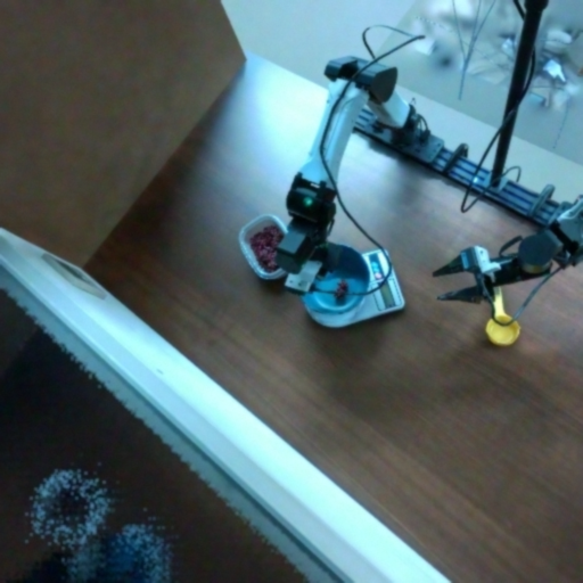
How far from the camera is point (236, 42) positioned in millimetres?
1468

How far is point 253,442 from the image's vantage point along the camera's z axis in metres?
0.956

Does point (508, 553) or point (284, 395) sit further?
point (284, 395)

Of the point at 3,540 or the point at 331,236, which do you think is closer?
the point at 3,540

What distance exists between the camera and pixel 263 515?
75.8 centimetres

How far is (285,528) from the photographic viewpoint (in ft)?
2.520

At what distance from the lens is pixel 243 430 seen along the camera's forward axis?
985 millimetres

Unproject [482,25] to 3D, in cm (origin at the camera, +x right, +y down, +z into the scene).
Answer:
(81.1, -113.1, 221.9)

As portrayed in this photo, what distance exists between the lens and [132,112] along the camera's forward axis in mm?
1309

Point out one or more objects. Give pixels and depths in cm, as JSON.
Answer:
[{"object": "clear plastic container", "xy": [261, 221], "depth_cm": 130.0}]

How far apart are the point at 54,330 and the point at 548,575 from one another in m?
1.014

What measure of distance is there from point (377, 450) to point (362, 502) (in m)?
0.113

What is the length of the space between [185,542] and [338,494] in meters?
0.597

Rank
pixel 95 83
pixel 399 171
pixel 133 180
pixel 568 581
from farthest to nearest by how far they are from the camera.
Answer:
pixel 133 180 > pixel 399 171 > pixel 95 83 > pixel 568 581

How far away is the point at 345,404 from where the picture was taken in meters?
1.182

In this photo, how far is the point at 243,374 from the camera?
1265 mm

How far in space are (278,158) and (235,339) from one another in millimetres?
507

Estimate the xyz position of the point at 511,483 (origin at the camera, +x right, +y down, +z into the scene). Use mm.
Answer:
(444, 387, 1053)
